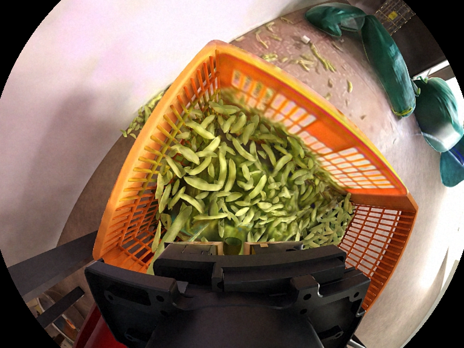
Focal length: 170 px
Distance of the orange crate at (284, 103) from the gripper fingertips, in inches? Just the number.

8.3

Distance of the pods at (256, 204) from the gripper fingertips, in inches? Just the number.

6.1

